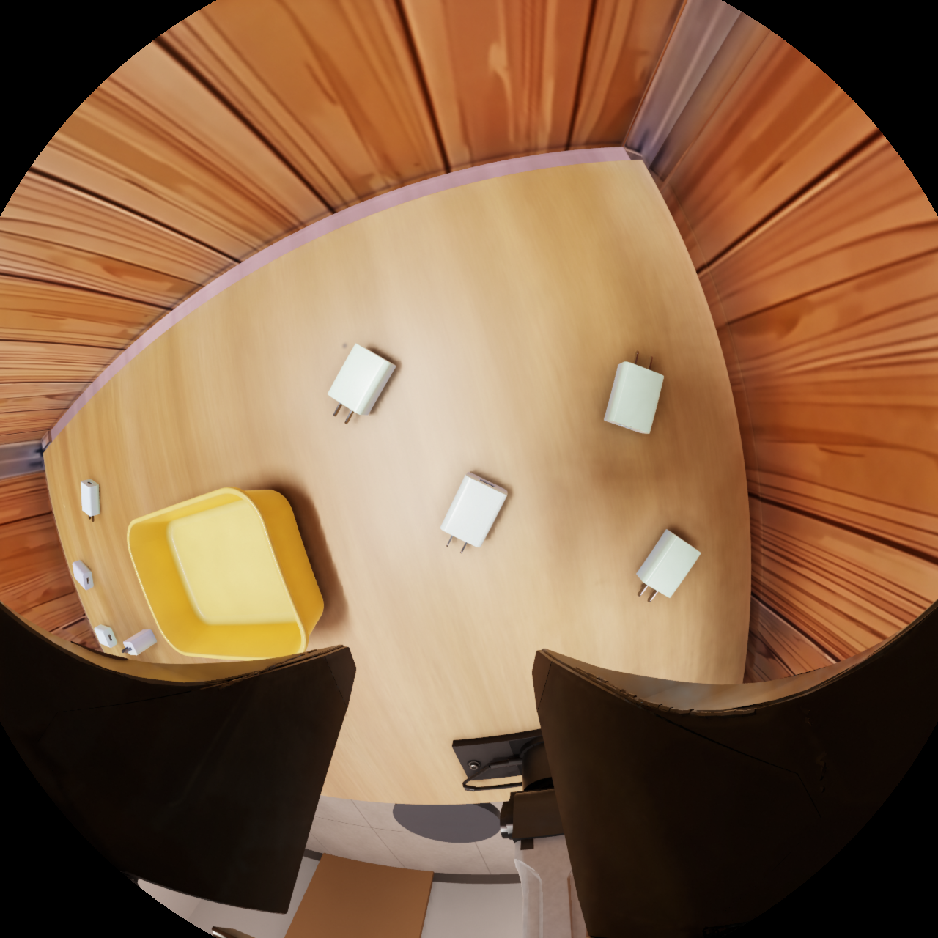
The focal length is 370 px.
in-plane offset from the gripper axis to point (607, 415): Right 0.12 meters, up 0.02 meters.
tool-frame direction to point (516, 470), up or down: Down.
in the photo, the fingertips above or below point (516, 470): Below.
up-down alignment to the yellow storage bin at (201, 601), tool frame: Down 0.20 meters.
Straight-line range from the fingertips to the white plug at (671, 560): 0.25 meters.
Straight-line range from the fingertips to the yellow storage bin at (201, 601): 0.43 meters.
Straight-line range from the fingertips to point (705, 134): 0.41 meters.
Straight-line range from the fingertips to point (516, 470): 0.21 meters.
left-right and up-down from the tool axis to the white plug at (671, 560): Right 0.18 meters, down 0.09 meters.
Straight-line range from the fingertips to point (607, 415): 0.23 meters.
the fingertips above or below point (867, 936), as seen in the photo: Above.
